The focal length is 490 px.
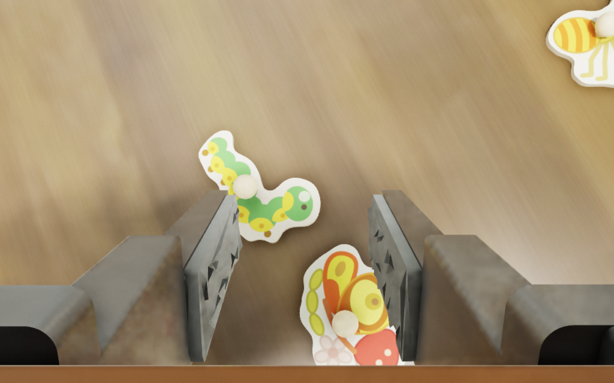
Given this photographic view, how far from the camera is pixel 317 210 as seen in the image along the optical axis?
0.822ft

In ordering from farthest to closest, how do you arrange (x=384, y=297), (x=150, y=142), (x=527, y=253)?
(x=150, y=142) → (x=527, y=253) → (x=384, y=297)

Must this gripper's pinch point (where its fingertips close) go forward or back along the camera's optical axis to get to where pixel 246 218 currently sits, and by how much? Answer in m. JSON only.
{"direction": "forward", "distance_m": 0.145}

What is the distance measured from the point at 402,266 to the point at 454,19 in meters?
0.239

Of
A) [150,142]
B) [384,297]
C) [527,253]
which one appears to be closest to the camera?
[384,297]

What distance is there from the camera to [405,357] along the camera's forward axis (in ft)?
0.233

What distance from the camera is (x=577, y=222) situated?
9.70 inches

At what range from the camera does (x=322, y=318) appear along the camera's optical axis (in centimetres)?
24.0

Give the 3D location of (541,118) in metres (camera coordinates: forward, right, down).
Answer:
(0.258, 0.124, -0.039)

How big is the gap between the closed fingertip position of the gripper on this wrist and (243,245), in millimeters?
151

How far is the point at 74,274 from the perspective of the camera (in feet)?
0.835

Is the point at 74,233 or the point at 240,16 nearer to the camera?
the point at 74,233

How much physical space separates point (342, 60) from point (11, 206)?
7.76 inches

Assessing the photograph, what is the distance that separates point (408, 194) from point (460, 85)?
0.222 feet

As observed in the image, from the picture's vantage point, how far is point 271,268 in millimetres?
250

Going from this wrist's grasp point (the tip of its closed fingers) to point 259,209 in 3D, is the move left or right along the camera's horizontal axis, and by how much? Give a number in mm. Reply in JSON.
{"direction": "left", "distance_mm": 24}

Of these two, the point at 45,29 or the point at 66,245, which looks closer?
the point at 66,245

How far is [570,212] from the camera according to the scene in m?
0.247

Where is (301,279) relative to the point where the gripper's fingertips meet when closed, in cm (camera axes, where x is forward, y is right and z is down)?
(14.1, -0.2, 3.7)

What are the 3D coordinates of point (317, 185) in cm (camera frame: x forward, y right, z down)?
(25.7, 0.6, -0.3)

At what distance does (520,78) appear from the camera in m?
0.263

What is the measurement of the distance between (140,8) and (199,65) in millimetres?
52

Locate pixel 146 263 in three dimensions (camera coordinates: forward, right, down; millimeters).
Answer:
(57, -19, 8)

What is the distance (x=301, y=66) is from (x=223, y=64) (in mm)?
44

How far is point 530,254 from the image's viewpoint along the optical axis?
0.244m

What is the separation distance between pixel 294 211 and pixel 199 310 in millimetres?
183

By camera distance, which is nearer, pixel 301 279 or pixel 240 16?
pixel 301 279
